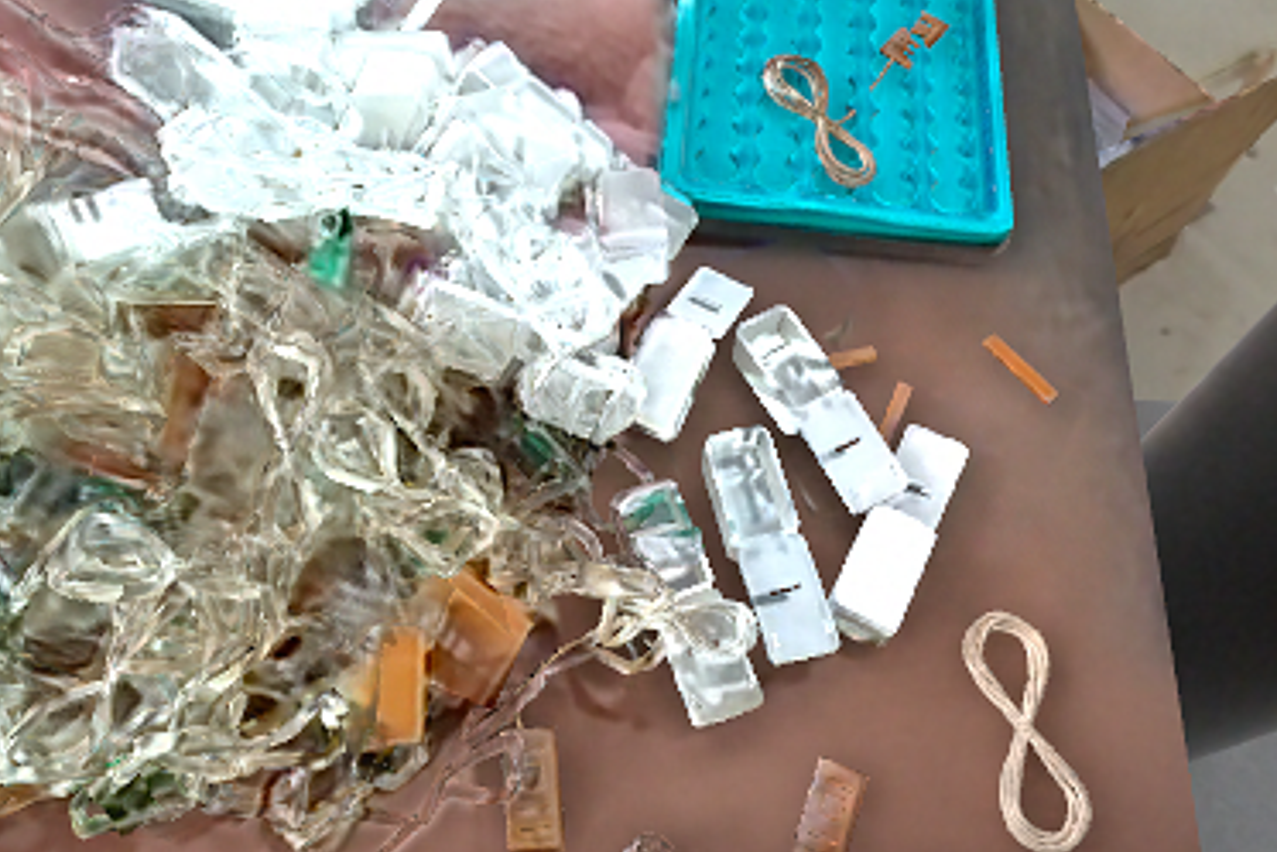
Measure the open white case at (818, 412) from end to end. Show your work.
Actual span ≈ 5.4 cm
Edge pixels: (751, 318), (882, 502)
Span in pixels = √((882 − 751)² + (502 − 318)²) = 226 px
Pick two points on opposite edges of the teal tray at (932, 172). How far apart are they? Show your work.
Actual span ≈ 9.2 cm
Edge pixels: (667, 102), (1002, 102)
Span in pixels = 1002 − 667 = 335 px
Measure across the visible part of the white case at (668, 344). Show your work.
Actual span ≈ 1.7 cm
Edge pixels: (644, 331), (708, 365)
Span in pixels = √((708 − 644)² + (365 − 331)²) = 72 px
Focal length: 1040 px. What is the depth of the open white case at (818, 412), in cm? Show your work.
Depth = focal length × actual span / span in pixels = 1040 × 5.4 / 226 = 24.8 cm
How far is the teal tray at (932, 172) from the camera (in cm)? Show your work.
Depth = focal length × actual span / span in pixels = 1040 × 9.2 / 335 = 28.6 cm
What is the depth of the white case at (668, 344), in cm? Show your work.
Depth = focal length × actual span / span in pixels = 1040 × 1.7 / 72 = 24.6 cm
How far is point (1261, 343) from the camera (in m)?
0.334
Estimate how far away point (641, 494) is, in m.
0.231
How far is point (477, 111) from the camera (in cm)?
23.6
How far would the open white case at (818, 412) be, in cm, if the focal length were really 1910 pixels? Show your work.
Depth = focal length × actual span / span in pixels = 1910 × 5.4 / 226 = 45.6 cm
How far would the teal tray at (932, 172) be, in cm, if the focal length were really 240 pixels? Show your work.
Depth = focal length × actual span / span in pixels = 240 × 9.2 / 335 = 6.6 cm
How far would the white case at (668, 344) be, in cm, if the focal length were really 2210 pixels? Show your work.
Depth = focal length × actual span / span in pixels = 2210 × 1.7 / 72 = 52.2 cm
